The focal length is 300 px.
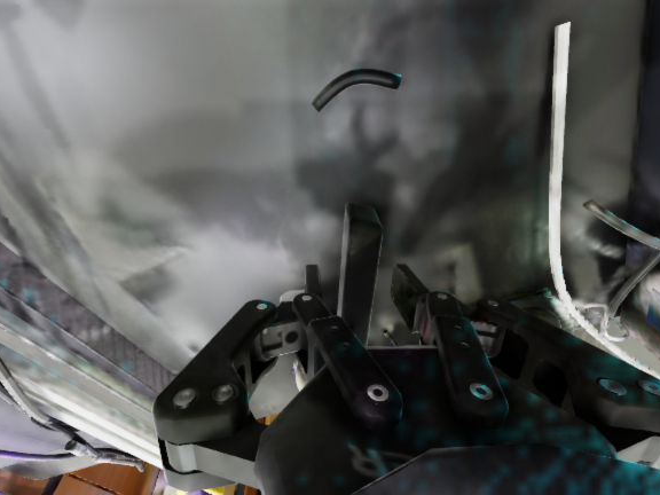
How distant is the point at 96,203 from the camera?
0.146 meters

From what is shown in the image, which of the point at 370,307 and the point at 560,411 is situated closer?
the point at 560,411

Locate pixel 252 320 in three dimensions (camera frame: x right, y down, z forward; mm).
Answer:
(-29, 27, 108)

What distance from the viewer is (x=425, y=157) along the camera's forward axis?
15.2 centimetres

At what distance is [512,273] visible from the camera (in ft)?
0.667

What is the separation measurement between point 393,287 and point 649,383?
100mm

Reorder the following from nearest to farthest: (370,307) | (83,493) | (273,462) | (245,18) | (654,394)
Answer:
(273,462) → (654,394) → (245,18) → (370,307) → (83,493)

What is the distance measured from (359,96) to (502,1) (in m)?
0.061

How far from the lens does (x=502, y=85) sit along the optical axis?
0.137 metres

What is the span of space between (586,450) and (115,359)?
0.780ft

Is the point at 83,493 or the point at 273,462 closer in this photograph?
the point at 273,462

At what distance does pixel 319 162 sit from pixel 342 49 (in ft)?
0.154

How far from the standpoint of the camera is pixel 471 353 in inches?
3.55

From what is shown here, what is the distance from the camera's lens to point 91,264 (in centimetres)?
16.7

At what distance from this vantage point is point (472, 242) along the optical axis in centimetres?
18.5

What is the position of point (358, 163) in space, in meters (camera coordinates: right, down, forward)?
(0.013, -0.042, 0.149)

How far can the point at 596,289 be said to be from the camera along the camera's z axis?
0.220 metres

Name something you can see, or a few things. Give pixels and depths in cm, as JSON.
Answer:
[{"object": "black bar", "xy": [354, 289], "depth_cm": 16.5}]
